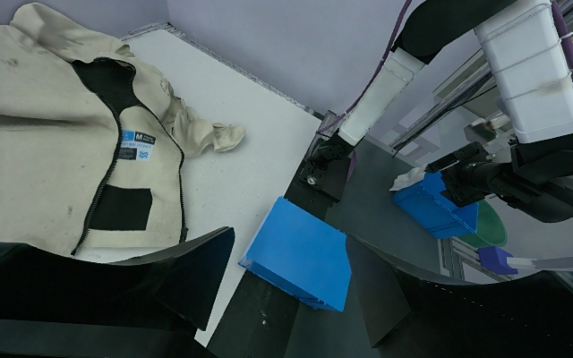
* **closer: point (314,46) or the blue bin @ (315,245):** blue bin @ (315,245)
* **point (81,239) z-depth (cm):** 33.1
* **estimated depth of point (245,148) (cm):** 55.0
* **point (30,115) range from camera (cm):** 34.5
